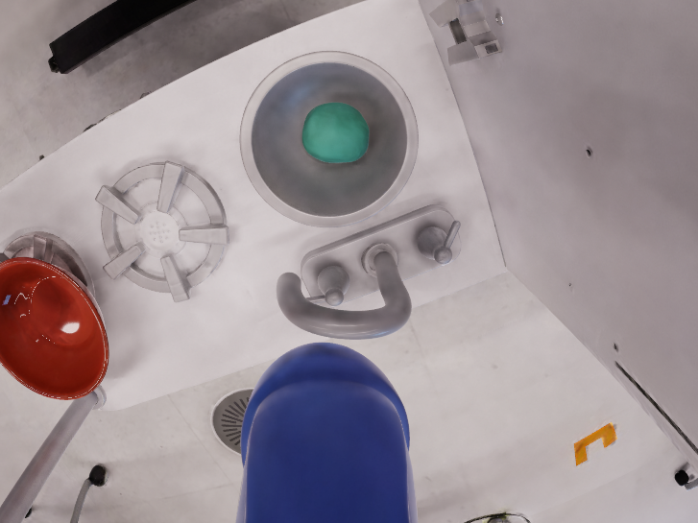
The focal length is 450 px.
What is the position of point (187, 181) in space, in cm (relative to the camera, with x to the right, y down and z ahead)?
(-14.8, -7.5, 39.6)

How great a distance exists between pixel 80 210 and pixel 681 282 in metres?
0.492

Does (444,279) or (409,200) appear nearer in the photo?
(409,200)

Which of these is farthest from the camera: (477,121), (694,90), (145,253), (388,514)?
(145,253)

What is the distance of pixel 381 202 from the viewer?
426mm

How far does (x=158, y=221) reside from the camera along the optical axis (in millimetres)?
403

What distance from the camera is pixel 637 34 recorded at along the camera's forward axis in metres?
0.132

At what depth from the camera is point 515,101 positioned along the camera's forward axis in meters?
0.275

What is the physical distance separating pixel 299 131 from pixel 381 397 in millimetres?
387

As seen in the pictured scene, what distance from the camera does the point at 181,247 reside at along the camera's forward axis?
0.416 m

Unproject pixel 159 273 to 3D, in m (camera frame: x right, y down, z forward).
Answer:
(-0.191, 0.011, 0.431)

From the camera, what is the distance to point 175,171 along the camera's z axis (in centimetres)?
37.8

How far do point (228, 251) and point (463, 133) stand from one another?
255mm

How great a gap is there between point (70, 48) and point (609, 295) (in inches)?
34.41

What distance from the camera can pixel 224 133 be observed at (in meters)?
0.395

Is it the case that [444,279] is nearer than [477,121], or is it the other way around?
[477,121]

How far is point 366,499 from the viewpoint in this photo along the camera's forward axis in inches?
3.20
